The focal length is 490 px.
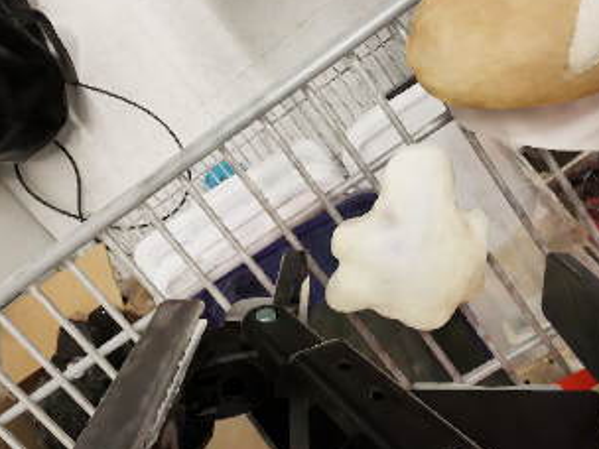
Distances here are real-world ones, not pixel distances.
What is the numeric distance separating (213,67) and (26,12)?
1.006 feet

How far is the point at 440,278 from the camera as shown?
0.167 metres

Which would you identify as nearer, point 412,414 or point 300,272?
point 412,414

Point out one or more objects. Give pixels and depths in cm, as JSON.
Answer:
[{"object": "toy knife", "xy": [590, 125], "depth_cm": 16.9}, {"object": "white plush toy", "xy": [422, 280], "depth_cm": 16.7}]

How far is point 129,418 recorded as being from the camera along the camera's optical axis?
0.084 metres

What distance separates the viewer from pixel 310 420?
0.098m

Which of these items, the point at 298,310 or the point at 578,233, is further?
the point at 578,233

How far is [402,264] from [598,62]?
84 mm

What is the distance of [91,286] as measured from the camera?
0.696ft

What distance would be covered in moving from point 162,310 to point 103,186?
3.072 ft

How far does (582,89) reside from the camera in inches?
5.28

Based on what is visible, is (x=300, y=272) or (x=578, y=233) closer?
(x=300, y=272)

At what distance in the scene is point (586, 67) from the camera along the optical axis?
12.5 centimetres

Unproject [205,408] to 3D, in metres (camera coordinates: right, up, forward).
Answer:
(-0.020, -0.040, 0.117)

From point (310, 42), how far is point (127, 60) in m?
0.337

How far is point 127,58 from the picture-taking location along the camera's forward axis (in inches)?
34.74

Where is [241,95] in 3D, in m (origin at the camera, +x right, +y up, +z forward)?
(-0.106, 0.246, 0.894)

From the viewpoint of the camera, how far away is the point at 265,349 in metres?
0.109
